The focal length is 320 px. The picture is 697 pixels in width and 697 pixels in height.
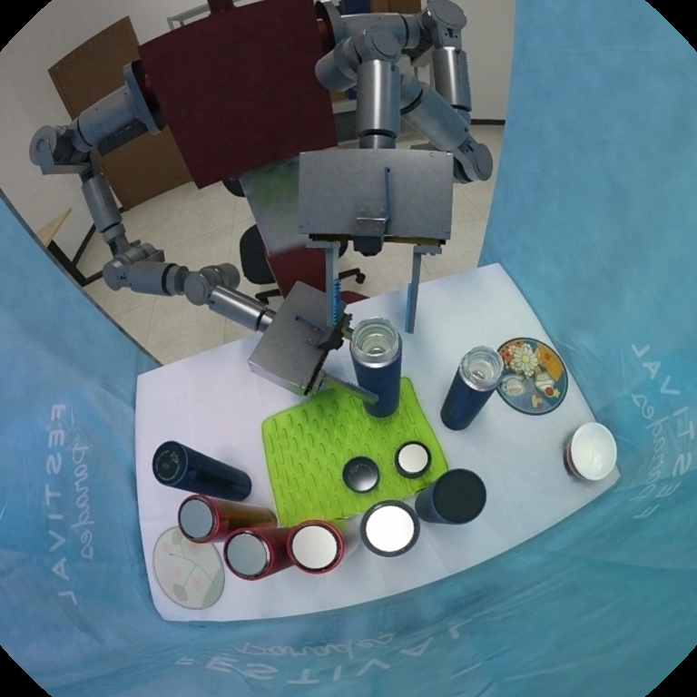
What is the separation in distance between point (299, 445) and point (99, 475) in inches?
16.52

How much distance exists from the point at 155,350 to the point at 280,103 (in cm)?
174.3

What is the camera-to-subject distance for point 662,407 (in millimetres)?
313

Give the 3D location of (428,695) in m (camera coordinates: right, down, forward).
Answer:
(0.061, 0.264, 0.128)

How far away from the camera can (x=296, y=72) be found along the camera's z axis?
0.347 metres

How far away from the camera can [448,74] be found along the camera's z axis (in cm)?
34.7

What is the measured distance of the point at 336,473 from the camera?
0.529m

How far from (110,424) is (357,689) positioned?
654 millimetres

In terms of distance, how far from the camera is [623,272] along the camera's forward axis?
1.141 feet

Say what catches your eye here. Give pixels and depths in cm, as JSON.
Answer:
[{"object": "round printed placemat", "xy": [525, 386], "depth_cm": 56.6}, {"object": "pale round disc", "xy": [188, 565], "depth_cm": 45.4}, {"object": "open dark blue thermos", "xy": [481, 370], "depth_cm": 42.8}]

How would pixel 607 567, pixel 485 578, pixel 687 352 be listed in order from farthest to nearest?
pixel 485 578 > pixel 687 352 > pixel 607 567

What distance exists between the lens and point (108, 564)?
36.8 centimetres

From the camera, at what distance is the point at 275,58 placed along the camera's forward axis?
319 millimetres

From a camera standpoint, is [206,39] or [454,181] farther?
[454,181]

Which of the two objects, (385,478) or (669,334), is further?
(385,478)

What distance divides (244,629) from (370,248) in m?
0.594

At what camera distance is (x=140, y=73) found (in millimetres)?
284

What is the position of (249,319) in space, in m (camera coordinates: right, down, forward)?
(-0.138, -0.040, 0.423)
